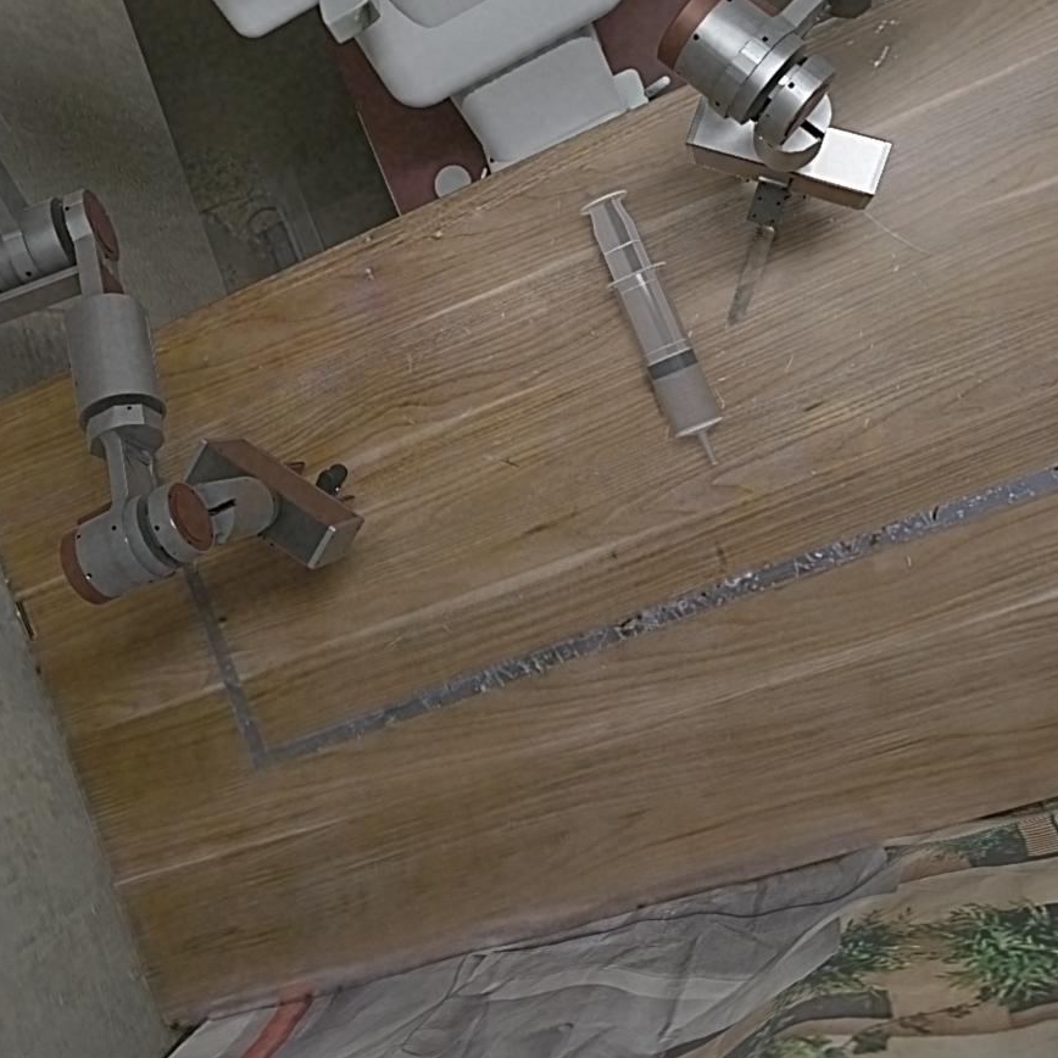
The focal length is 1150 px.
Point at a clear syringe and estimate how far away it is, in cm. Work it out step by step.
Location: (657, 352)
Edge pixels: (597, 199), (708, 428)
Size in pixels = sqrt((708 - 597)^2 + (428 - 199)^2) = 254 px
Real size ≈ 24.4 cm
Depth = focal length * real size / size in pixels = 1150 * 24.4 / 254 = 110.5 cm
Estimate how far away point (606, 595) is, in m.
1.146
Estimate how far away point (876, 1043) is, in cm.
74.2
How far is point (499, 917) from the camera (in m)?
1.184
